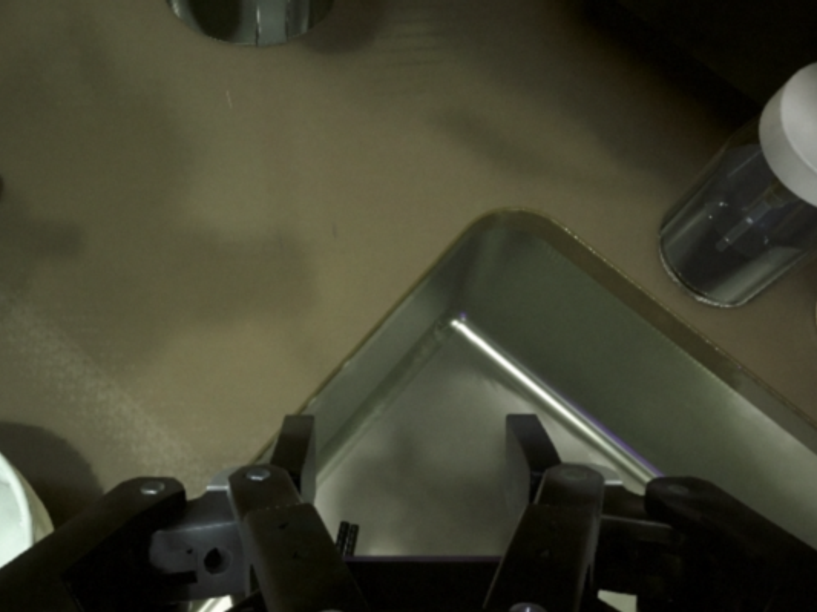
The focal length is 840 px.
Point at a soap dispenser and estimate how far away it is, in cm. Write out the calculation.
Position in the image: (739, 252)
Edges: (696, 176), (797, 271)
Span in the image = √((797 − 696)² + (271 − 176)²) = 139 px
True span ≈ 5.9 cm
Distance from the camera = focal length × true span / span in the image = 840 × 5.9 / 139 = 35.7 cm
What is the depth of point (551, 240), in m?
0.428
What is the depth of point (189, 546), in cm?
15.3
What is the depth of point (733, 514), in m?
0.145
